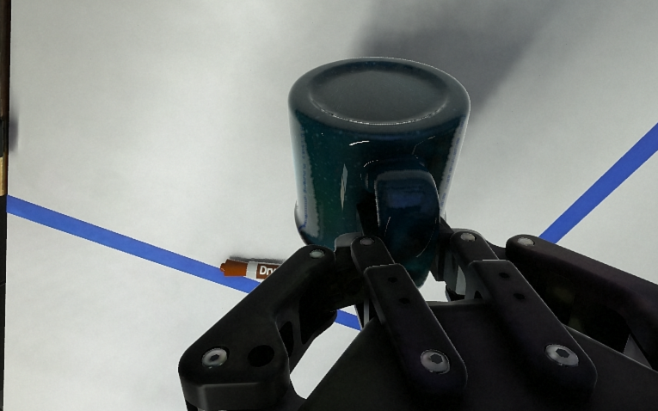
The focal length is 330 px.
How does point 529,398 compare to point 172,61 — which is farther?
point 172,61

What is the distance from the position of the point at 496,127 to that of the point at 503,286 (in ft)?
0.781

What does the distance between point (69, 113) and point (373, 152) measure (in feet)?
0.926

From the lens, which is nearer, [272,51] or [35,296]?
[272,51]

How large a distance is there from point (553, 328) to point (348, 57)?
0.763ft

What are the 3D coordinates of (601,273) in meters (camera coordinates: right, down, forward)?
(0.080, 0.020, 0.096)

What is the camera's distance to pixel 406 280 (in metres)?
0.091

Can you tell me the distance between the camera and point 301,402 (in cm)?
7.4

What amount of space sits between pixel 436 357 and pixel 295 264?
0.054 m

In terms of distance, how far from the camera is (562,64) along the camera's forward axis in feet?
0.829

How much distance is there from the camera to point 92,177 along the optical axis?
317mm

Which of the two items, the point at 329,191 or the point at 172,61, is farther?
the point at 172,61

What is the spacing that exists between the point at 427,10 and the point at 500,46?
64 mm

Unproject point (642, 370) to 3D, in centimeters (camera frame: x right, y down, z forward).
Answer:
(6.6, 3.4, 7.0)

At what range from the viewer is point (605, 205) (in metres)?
0.325

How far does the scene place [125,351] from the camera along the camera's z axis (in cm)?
46.5

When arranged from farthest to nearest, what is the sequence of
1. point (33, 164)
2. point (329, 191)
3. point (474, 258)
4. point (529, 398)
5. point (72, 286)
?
1. point (72, 286)
2. point (33, 164)
3. point (329, 191)
4. point (474, 258)
5. point (529, 398)

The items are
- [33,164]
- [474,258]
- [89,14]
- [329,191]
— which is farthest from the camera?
[33,164]

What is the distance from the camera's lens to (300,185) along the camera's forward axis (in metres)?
0.186

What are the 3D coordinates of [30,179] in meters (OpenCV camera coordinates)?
(-0.278, -0.026, 0.319)

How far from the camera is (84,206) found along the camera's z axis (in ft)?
1.100

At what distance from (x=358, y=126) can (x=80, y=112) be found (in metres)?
0.265

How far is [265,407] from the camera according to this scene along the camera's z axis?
2.86 inches
